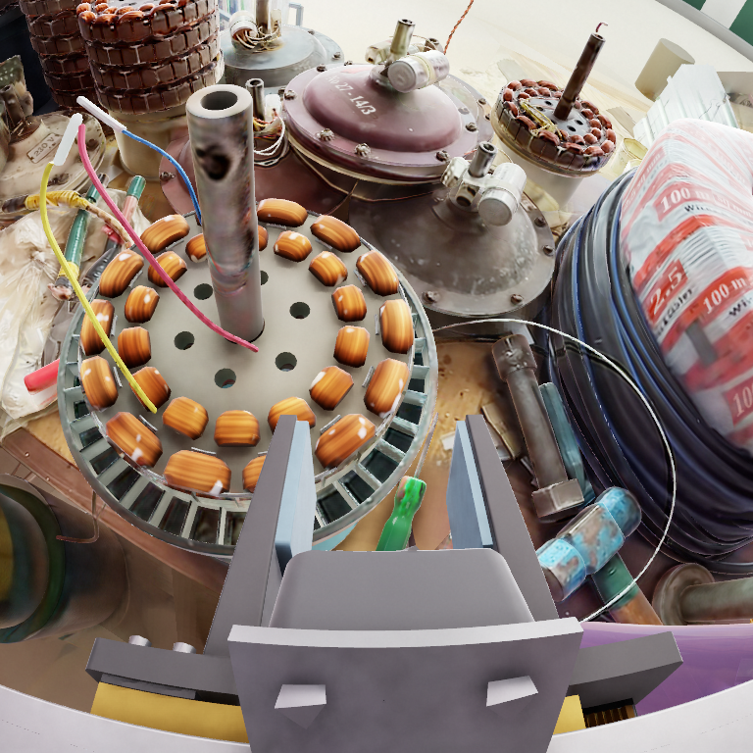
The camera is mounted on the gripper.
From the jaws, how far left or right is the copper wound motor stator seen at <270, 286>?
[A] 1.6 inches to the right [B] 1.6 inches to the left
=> B
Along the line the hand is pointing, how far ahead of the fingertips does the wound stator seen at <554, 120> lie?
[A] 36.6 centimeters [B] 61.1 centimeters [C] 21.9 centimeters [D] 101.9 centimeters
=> A
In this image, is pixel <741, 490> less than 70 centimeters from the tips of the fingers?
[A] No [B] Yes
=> B
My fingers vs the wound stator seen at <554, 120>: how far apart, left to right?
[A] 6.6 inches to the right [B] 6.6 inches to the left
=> A
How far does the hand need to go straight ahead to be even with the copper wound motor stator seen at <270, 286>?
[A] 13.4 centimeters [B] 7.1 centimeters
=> B
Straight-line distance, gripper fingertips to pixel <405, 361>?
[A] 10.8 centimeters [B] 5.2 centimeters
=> B
